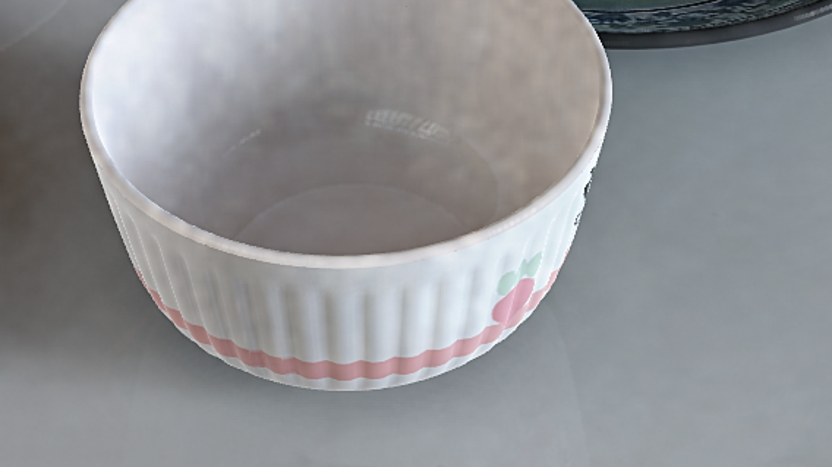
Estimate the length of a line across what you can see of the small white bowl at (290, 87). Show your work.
Physical span ~ 11.2 cm
Edges: (118, 230), (609, 67)
Span in pixels = sqrt((609 - 118)**2 + (230 - 67)**2) = 517 px
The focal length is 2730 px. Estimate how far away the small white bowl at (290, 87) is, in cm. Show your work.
Depth = focal length * physical span / span in pixels = 2730 * 11.2 / 517 = 59.1 cm
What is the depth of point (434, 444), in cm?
59.2
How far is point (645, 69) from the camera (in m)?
0.694
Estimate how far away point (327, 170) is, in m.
0.647
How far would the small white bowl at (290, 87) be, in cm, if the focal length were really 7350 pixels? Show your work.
Depth = focal length * physical span / span in pixels = 7350 * 11.2 / 517 = 159.2 cm
